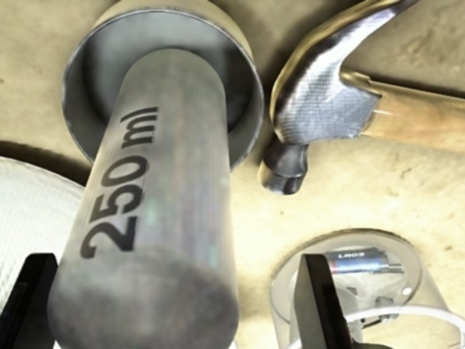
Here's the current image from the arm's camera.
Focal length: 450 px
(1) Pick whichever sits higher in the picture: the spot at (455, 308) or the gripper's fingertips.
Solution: the gripper's fingertips
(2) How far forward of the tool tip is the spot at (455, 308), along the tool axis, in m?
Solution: 0.115 m
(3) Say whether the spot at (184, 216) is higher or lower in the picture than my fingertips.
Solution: higher
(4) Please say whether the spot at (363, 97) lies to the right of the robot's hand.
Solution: yes
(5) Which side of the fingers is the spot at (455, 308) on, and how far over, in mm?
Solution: right: 190 mm
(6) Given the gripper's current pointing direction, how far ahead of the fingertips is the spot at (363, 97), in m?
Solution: 0.092 m
